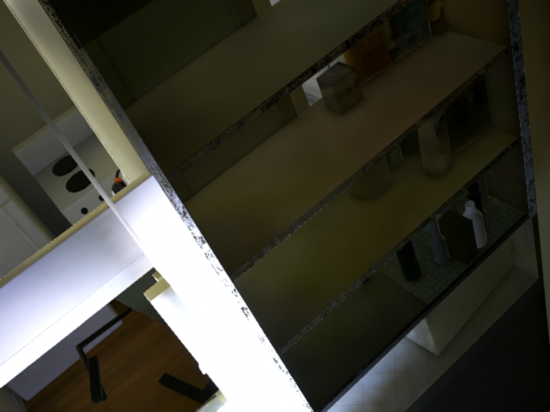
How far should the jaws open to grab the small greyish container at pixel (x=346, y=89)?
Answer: 0.3 ft
